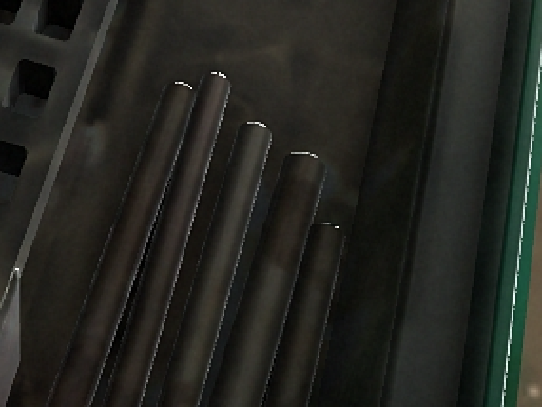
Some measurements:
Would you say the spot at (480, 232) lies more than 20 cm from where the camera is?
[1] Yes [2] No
1
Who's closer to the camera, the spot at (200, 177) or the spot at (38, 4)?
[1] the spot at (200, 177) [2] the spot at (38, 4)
2
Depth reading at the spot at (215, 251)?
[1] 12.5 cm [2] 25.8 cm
2
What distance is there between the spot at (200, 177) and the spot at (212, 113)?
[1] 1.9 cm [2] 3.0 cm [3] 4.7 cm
1
